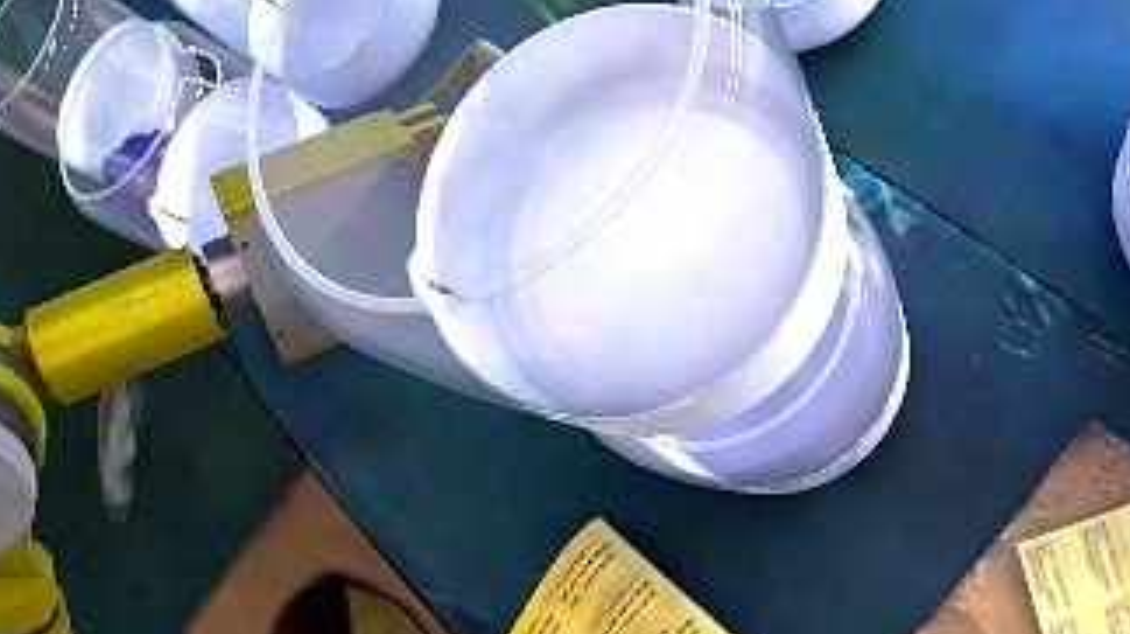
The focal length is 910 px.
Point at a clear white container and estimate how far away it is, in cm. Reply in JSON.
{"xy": [596, 257], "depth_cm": 21.1}
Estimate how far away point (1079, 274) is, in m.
0.524
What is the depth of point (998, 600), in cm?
47.7
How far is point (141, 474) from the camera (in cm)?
173.5
